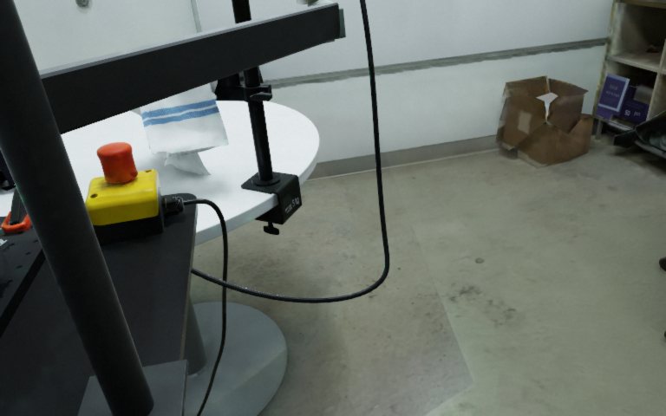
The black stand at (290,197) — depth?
roughly 36.6 in

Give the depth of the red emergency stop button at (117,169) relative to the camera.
roughly 21.3 in

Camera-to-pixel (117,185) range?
roughly 21.8 in

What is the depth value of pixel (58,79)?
roughly 9.6 in

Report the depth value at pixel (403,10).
roughly 88.6 in

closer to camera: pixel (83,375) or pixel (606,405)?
pixel (83,375)

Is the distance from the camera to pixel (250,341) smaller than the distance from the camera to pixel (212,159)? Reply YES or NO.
NO

